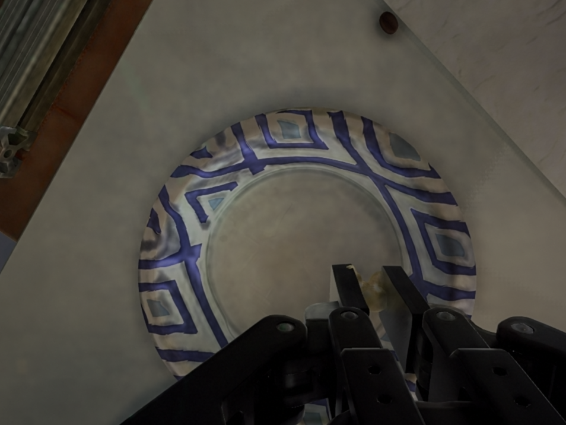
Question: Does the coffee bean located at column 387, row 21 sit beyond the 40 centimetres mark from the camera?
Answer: no

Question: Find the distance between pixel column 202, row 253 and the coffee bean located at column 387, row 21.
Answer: That's roughly 14.8 centimetres.

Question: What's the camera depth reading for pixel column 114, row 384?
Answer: 24.3 centimetres.

